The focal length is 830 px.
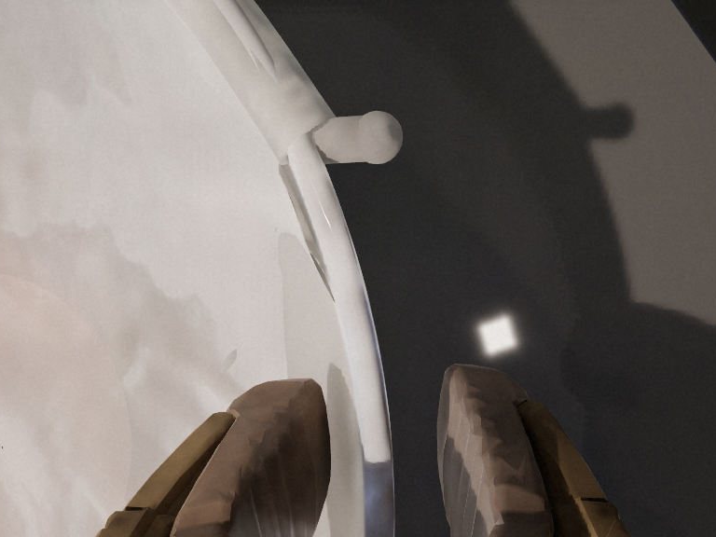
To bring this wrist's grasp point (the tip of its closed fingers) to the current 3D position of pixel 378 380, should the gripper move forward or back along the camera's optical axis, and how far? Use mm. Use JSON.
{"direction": "back", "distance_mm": 29}

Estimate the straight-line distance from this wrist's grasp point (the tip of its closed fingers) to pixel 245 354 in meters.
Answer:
0.049

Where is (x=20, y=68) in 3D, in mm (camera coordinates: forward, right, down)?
(221, -89, -52)

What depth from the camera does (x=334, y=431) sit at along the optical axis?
0.546ft

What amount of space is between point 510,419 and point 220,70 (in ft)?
0.254

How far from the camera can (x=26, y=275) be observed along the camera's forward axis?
9.77 inches

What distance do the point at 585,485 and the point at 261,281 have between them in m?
0.092

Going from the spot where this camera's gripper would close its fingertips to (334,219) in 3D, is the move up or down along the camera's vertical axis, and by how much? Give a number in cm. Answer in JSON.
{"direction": "up", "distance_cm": 3.5}

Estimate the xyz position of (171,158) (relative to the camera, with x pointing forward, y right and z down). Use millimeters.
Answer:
(203, -45, -27)

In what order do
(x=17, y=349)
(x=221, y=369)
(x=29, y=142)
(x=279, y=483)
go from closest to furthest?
(x=279, y=483) < (x=221, y=369) < (x=29, y=142) < (x=17, y=349)

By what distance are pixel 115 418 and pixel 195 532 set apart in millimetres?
135

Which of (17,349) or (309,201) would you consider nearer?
(309,201)

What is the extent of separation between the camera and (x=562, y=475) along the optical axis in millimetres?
124

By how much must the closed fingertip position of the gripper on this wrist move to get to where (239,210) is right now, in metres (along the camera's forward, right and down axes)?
(0.024, -0.032, -0.040)

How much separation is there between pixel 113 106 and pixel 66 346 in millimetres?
77

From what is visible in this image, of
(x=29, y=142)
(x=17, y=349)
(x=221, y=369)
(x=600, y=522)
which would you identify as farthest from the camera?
(x=17, y=349)

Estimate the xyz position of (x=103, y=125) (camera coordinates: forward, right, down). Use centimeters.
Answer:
(21.6, -6.5, -3.7)

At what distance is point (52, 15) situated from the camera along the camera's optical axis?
0.204 metres

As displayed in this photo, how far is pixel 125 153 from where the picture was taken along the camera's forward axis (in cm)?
21.4

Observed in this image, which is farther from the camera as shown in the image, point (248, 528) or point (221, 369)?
point (221, 369)

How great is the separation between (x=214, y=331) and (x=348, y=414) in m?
0.068

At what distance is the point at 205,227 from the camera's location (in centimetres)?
20.4

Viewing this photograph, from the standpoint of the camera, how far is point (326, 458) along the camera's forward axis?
0.157 metres

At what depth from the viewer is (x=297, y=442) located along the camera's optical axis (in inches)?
5.56

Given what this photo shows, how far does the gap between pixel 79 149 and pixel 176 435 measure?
3.19 inches

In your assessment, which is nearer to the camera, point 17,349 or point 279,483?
point 279,483

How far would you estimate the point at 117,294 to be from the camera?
0.766 ft
